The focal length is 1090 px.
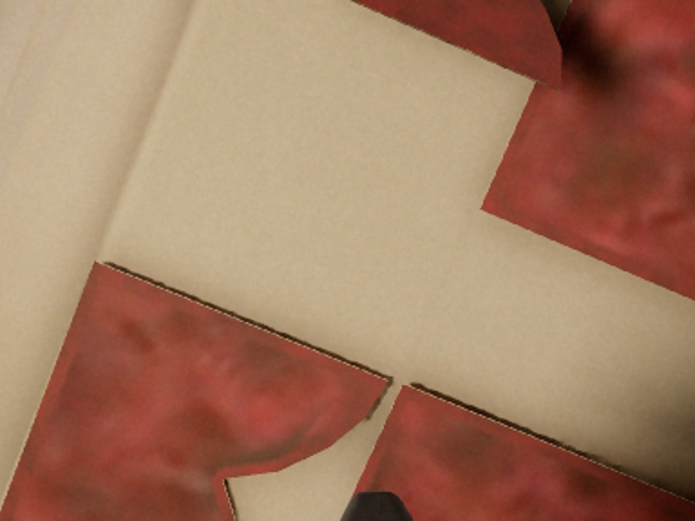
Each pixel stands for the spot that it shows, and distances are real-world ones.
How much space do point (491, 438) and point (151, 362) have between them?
7.4 cm

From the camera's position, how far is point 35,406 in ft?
0.801

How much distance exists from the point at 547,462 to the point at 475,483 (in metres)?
0.016

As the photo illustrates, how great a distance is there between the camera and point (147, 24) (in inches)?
8.97

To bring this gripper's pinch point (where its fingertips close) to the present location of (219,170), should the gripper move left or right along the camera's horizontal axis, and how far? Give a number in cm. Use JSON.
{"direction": "left", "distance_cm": 3.0}

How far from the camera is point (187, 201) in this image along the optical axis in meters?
0.228

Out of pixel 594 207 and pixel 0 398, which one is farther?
pixel 0 398

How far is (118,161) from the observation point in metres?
0.233

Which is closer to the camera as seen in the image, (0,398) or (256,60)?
(256,60)

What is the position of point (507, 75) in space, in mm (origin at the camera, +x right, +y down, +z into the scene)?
(33, -38, 222)

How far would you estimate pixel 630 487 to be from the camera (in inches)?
9.13

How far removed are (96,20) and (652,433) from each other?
14.7 cm

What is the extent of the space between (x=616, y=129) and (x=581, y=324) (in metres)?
0.042

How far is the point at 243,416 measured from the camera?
233 millimetres

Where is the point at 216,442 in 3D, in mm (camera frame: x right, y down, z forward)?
(-28, 39, 235)

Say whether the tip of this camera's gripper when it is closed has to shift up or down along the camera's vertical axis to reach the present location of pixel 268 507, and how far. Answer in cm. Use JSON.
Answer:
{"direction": "down", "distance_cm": 2.5}

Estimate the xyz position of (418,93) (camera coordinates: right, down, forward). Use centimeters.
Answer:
(1.5, -3.4, 22.3)

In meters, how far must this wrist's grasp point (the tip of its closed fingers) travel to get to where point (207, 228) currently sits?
0.125

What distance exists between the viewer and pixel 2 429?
0.245 meters

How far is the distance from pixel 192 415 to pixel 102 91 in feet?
0.233

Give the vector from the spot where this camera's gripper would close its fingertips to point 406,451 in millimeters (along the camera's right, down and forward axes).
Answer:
(9, 12, 119)

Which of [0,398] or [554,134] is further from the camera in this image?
[0,398]

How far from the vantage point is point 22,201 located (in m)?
0.236

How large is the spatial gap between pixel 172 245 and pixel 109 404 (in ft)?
0.121

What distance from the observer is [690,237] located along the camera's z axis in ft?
0.733
